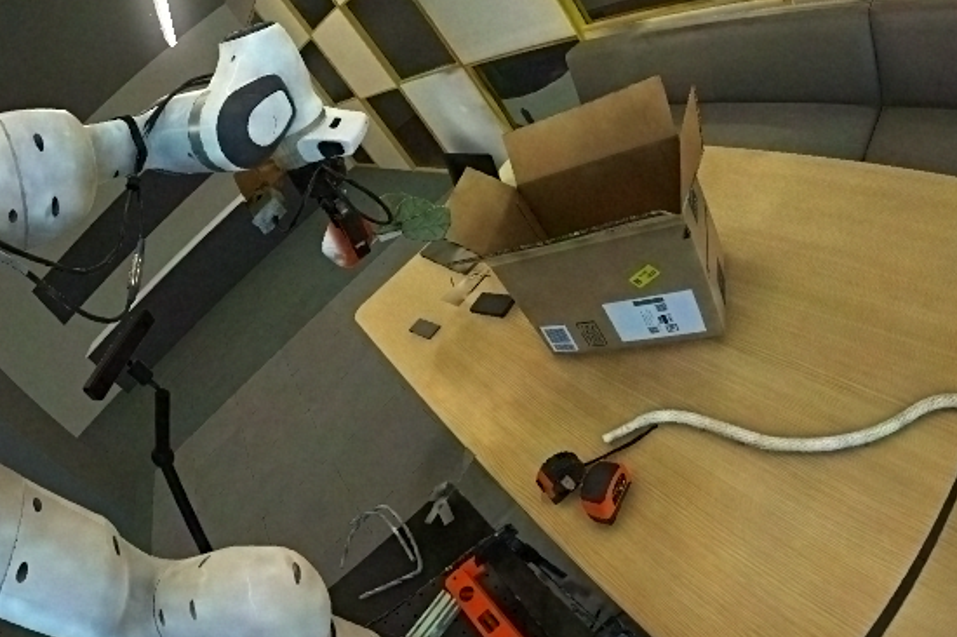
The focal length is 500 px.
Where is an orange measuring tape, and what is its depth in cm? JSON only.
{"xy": [606, 502], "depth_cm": 57.3}
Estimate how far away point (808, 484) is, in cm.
45.5
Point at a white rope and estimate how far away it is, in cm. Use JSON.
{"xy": [698, 420], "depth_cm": 62.0}
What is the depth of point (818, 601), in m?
0.34
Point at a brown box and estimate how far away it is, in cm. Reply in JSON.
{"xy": [601, 274], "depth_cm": 72.7}
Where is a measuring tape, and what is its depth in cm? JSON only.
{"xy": [561, 479], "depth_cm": 65.6}
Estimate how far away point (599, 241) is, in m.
0.68
